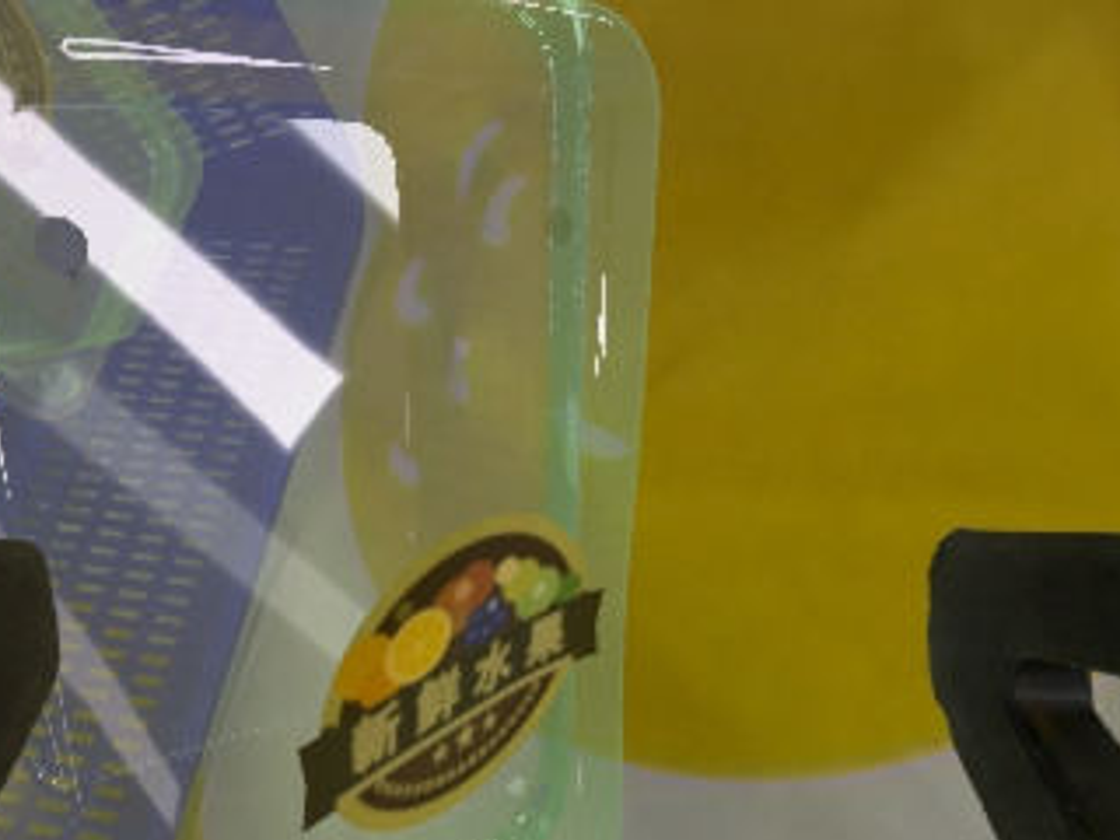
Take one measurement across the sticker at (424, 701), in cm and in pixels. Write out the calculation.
True size ≈ 5.5 cm
Edges: (330, 815), (566, 532)
Apparent size = √((566 − 330)² + (815 − 532)²) = 368 px
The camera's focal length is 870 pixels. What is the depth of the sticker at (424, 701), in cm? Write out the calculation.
Distance from the camera = focal length × true size ÷ apparent size = 870 × 5.5 ÷ 368 = 13.0 cm
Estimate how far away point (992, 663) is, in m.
0.073
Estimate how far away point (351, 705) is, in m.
0.116
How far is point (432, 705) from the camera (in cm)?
12.9
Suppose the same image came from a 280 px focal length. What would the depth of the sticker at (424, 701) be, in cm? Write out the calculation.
Distance from the camera = focal length × true size ÷ apparent size = 280 × 5.5 ÷ 368 = 4.2 cm
